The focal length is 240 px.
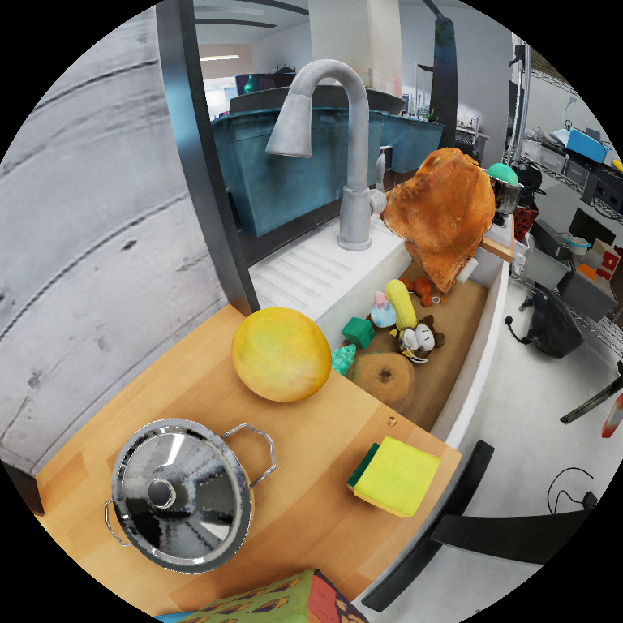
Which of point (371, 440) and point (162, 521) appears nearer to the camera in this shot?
point (162, 521)

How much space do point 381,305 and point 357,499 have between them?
0.232 m

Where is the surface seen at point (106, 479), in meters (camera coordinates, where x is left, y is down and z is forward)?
(0.169, 0.139, 0.107)

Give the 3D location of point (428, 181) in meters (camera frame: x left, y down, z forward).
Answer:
(-0.157, -0.175, 0.258)

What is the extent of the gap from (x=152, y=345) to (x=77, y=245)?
0.112 m

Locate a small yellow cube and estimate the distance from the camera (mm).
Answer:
(388, 483), 78 mm

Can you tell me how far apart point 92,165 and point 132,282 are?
0.093 metres

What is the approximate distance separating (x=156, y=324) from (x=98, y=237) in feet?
0.303

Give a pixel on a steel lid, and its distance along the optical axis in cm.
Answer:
(170, 468), 9.9 cm

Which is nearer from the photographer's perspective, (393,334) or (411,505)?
(411,505)

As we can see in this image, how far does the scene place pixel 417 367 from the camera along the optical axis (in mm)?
267

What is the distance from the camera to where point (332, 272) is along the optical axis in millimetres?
260

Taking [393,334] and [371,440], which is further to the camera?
[393,334]

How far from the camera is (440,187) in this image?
0.784 feet

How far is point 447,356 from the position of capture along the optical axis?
0.271 meters

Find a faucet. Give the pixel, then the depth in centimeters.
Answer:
(282, 139), 14.4 centimeters

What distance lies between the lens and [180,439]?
11.5 centimetres

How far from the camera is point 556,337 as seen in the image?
2.061ft

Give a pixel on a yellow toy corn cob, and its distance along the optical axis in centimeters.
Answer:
(404, 301), 30.5 centimeters

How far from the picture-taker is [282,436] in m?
0.144

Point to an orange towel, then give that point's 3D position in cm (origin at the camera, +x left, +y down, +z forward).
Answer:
(431, 208), at (-15.7, -13.5, 26.1)

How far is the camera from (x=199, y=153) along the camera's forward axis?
107 millimetres
